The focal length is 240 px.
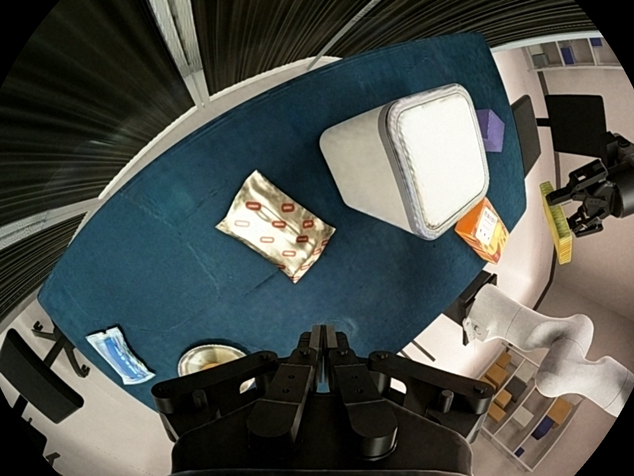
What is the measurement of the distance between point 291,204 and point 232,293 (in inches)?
6.25

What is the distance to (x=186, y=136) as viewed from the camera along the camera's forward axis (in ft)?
0.861

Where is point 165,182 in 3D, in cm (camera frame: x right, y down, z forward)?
(-19.8, -7.2, 26.7)

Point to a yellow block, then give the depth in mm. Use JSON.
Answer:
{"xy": [562, 244], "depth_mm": 194}

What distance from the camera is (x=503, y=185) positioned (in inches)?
20.73

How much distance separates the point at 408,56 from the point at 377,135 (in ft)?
1.016

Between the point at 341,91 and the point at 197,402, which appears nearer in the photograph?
the point at 197,402

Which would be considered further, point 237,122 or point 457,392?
point 237,122

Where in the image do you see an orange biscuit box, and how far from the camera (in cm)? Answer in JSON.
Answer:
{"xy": [474, 231], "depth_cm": 43.7}

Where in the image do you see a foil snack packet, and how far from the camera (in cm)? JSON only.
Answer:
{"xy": [260, 226], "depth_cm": 31.4}

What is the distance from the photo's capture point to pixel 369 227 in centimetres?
39.4

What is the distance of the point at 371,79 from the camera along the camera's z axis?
325 millimetres

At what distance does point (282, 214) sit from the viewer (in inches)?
12.62

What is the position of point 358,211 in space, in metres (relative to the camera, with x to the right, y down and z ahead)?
(0.067, -0.041, 0.379)

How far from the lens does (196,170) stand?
279mm

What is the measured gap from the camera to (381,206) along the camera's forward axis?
25.3cm

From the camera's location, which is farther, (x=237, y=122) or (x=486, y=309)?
(x=486, y=309)

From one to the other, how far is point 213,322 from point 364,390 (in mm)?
338

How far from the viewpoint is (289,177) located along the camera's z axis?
0.326m

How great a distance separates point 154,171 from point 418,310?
1.860ft

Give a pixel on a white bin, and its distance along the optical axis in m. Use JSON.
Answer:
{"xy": [438, 132], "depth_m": 0.192}
